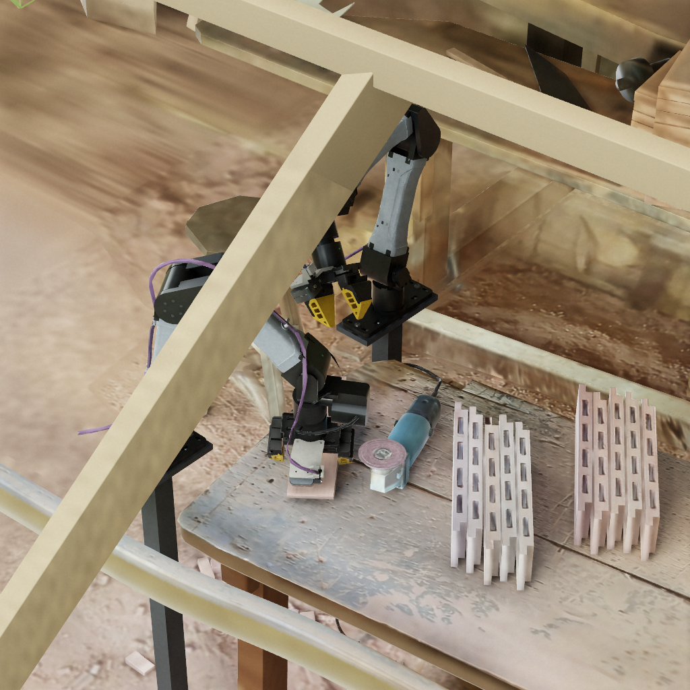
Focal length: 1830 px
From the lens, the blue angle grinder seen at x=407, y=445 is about 3.17 m away.
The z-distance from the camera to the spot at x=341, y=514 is 3.11 m.
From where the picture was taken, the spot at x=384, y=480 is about 3.10 m away.
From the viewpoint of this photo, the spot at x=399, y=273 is 3.46 m away.
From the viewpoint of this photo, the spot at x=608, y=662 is 2.84 m away.
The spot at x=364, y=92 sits 2.12 m from the camera.
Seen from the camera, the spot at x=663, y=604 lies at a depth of 2.94 m.
